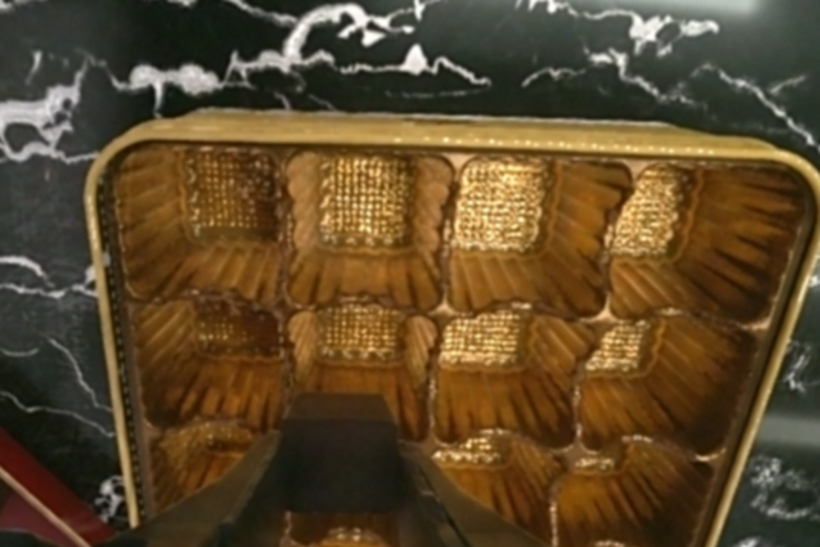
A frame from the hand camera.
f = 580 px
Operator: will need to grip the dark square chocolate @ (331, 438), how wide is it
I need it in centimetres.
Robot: 2.7 centimetres
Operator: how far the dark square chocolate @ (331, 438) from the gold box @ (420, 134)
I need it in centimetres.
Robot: 7.5 centimetres
